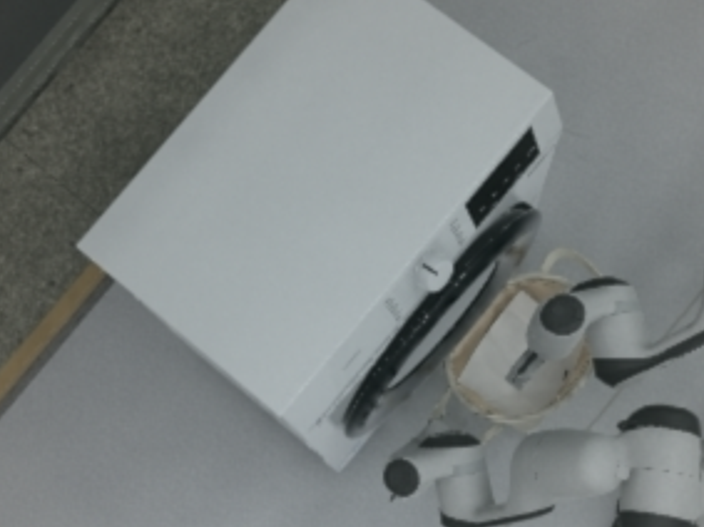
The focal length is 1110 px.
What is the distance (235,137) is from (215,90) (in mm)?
82

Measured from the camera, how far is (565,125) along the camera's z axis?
2.517 meters

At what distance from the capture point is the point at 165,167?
1.660 meters

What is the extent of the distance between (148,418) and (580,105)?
1.176m

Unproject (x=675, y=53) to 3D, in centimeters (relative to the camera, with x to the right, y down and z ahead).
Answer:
(70.4, -45.4, 254.4)

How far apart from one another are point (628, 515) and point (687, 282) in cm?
89.3

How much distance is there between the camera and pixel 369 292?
1590 millimetres

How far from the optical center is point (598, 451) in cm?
164.7

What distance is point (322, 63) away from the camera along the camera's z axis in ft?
5.531

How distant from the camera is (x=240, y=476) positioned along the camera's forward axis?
235.9 centimetres

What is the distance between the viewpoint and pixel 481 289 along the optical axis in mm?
2058

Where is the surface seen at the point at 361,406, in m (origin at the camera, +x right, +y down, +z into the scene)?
(0.016, 0.230, 1.773)

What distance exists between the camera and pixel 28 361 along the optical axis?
2353 mm

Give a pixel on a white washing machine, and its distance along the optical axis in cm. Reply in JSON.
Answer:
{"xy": [366, 262], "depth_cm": 160.2}
